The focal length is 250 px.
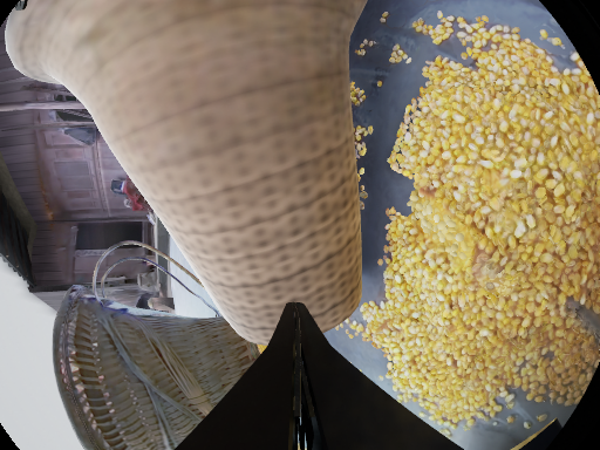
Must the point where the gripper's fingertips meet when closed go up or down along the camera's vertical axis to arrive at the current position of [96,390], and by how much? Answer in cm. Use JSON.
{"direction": "down", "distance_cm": 34.3}

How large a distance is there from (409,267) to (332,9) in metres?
0.32

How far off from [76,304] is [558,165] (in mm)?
953

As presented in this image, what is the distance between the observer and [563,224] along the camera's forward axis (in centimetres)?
13.0

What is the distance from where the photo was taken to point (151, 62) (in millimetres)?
144

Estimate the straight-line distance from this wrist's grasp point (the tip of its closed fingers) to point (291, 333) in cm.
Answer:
2.7

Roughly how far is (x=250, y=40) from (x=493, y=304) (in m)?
0.35

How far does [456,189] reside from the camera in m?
0.22

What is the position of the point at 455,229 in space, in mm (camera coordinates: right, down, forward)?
(160, 4, 221)

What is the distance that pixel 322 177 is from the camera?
23.7 cm

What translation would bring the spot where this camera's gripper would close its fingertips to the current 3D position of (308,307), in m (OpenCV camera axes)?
(0.013, 0.059, 0.180)

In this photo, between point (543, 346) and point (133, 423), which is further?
point (133, 423)

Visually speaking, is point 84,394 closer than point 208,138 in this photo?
No

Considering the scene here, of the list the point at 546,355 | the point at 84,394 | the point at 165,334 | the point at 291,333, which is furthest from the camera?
the point at 165,334

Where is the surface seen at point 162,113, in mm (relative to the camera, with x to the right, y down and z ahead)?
(-113, -92, 167)

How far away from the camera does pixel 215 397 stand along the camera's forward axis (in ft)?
1.73

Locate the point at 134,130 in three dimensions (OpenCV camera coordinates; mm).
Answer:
(-147, -83, 174)

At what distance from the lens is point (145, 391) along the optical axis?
42.2cm

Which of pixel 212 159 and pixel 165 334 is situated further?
pixel 165 334

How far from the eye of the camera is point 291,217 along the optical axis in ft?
0.76

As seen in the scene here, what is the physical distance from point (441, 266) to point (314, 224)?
159mm

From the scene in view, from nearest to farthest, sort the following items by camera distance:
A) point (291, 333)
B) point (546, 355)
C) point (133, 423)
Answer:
point (291, 333)
point (546, 355)
point (133, 423)

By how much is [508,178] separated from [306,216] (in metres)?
0.20

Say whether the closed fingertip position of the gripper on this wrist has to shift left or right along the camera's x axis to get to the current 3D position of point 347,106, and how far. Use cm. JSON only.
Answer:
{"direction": "right", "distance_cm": 5.6}

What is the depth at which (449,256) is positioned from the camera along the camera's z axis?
0.24m

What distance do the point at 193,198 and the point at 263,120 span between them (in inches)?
3.58

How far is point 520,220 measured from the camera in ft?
0.53
